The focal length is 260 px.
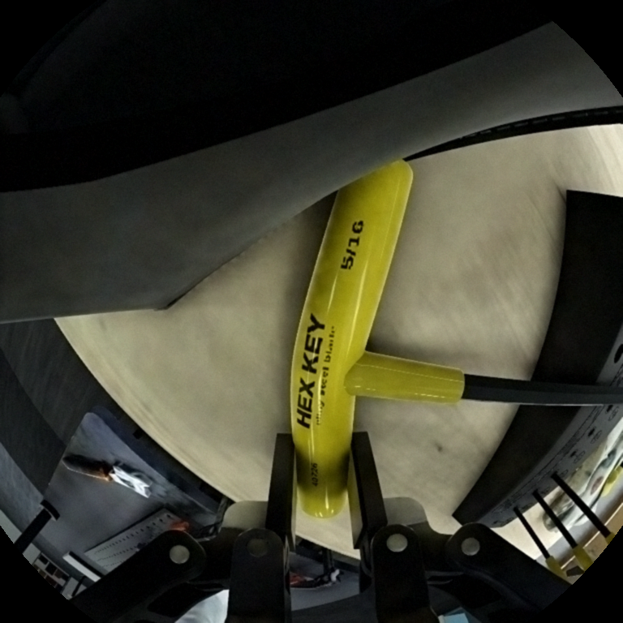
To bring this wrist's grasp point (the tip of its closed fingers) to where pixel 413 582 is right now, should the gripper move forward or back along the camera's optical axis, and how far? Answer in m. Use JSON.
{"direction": "back", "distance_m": 0.057}

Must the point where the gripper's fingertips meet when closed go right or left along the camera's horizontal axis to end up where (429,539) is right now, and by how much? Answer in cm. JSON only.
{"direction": "right", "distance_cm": 2.7}

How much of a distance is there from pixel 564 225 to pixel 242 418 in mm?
178

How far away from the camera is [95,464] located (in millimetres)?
215

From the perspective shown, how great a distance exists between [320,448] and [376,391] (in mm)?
25

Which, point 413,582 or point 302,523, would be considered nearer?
point 413,582

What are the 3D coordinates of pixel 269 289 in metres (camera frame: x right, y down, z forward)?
(-0.014, -0.007, 0.083)

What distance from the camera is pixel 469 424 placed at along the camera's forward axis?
0.10m

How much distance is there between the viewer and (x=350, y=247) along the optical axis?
0.204 ft

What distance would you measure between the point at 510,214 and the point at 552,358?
0.232 feet

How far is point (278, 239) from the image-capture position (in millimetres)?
81

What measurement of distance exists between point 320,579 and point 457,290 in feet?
1.41

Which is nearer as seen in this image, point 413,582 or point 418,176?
point 413,582

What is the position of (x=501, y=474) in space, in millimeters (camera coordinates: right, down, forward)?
(100, 86, 92)

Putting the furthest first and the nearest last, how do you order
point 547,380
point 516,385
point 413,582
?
point 547,380 > point 516,385 > point 413,582

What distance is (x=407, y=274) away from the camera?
3.31 inches

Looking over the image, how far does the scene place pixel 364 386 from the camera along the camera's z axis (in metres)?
0.07

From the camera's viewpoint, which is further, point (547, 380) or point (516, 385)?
point (547, 380)

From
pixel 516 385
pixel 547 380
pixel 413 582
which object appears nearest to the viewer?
pixel 413 582

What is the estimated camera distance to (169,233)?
27mm

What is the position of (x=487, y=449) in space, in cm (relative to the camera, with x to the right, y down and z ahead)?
(9.2, 7.2, 10.1)

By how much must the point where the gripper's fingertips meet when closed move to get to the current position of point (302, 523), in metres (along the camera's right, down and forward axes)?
(-0.009, 0.058, 0.016)

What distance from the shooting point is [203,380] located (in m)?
0.09

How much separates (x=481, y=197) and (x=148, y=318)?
0.14 meters

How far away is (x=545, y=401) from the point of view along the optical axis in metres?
0.06

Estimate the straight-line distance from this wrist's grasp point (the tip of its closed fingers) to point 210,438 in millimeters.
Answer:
45

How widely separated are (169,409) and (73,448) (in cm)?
34.1
